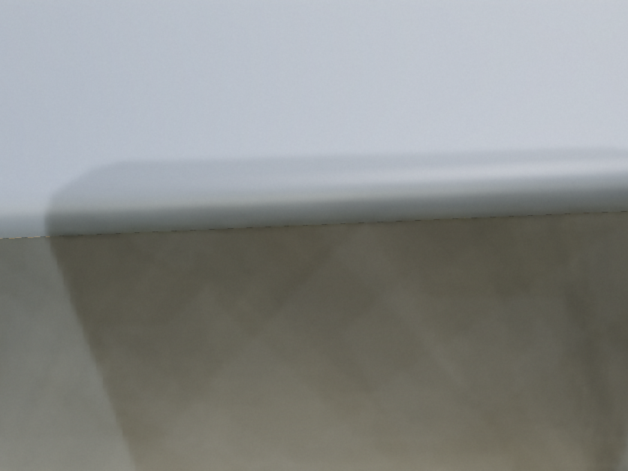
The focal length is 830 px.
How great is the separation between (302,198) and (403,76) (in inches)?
0.45

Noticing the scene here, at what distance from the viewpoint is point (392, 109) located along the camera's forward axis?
0.05 m

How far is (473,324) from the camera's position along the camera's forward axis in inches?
1.92

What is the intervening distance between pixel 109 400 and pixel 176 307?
1.1 cm

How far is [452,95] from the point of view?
48 millimetres

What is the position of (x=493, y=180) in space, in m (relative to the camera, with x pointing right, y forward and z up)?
(0.009, 0.043, 0.003)

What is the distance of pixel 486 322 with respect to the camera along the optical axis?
49mm

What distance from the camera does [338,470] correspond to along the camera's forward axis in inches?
2.38

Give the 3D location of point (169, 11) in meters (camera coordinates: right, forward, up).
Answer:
(-0.010, 0.056, 0.015)

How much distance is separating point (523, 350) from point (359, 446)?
0.57 inches

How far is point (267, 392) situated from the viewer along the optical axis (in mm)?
54

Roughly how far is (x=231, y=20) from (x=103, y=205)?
0.059ft

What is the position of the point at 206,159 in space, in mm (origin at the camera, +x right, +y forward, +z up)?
(-6, 45, 4)

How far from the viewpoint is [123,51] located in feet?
0.17

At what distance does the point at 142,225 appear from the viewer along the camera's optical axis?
43mm

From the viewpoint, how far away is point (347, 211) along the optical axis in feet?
0.14
